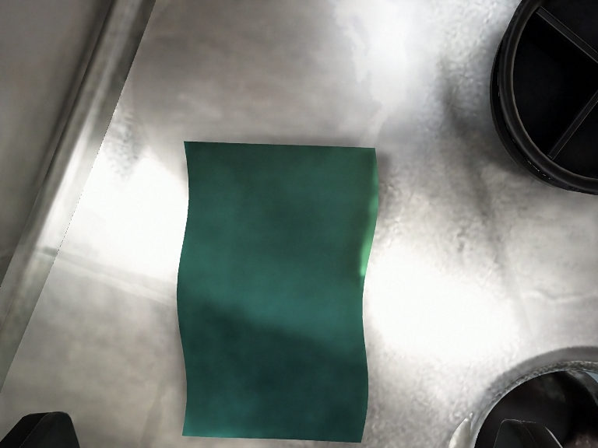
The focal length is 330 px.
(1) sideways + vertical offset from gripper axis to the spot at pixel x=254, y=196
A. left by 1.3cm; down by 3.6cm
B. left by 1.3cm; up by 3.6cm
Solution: B.
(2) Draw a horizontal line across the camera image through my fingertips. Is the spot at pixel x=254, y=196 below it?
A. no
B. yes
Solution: A.
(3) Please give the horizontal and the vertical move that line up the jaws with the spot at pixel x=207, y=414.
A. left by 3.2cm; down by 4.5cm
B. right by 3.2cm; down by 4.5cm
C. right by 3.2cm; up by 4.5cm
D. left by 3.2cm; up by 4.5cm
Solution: A.
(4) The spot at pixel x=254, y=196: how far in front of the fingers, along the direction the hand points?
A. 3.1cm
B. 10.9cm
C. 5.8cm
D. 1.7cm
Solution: C.
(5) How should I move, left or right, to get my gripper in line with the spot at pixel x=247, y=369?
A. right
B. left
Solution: B.
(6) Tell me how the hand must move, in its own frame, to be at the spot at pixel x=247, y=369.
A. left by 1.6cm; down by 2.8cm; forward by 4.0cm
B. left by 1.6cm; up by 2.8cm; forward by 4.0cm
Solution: A.
